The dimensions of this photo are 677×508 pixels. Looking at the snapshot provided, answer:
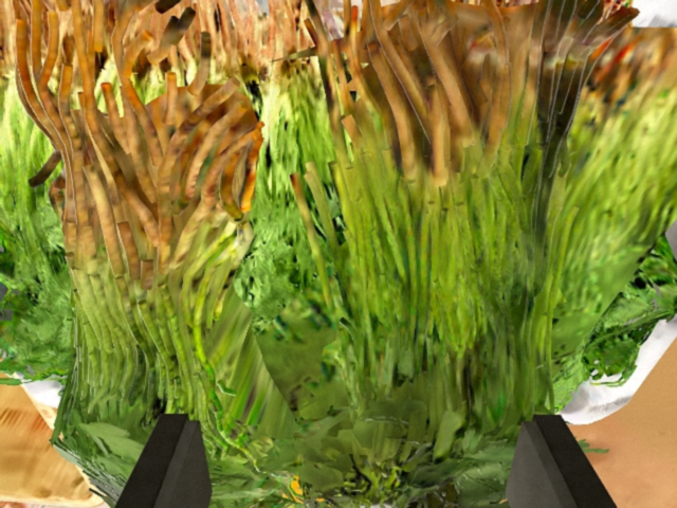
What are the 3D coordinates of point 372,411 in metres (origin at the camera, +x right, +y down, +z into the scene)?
(0.016, 0.074, 0.222)

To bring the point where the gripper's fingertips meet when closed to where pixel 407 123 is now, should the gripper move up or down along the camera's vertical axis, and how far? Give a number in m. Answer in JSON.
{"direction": "up", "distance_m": 0.102}

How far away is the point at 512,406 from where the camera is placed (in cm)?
20.8

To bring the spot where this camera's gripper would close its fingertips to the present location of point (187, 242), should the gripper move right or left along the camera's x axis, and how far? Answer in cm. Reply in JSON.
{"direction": "left", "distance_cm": 6.5}

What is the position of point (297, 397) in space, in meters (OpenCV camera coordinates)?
(-0.028, 0.097, 0.318)

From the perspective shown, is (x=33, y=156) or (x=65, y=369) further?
(x=65, y=369)

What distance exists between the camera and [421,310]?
20.4 centimetres

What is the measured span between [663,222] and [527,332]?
9.0 cm

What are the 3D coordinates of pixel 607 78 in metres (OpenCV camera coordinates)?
(0.102, -0.066, 0.178)

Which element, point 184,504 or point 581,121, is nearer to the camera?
point 184,504

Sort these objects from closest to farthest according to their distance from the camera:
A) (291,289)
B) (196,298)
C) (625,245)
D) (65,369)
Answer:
(196,298)
(625,245)
(291,289)
(65,369)

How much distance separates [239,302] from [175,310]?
4.8cm

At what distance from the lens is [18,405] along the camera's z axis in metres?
1.059

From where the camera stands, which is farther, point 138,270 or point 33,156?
point 33,156

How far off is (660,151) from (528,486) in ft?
0.529

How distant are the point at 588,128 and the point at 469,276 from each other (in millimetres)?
77

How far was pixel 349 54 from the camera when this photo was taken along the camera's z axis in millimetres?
172

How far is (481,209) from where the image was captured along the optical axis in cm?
18.0

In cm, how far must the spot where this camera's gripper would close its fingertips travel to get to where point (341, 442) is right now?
13.0

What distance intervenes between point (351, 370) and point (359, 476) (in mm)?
87

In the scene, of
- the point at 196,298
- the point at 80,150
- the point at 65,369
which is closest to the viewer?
the point at 80,150

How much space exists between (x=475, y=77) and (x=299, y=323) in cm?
16.3

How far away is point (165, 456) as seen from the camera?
0.103m

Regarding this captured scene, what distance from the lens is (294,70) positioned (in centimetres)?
28.4

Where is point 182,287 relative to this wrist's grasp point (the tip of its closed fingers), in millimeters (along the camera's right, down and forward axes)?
(-70, -38, 74)

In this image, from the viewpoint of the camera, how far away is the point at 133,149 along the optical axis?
6.45 inches

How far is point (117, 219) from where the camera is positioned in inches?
7.26
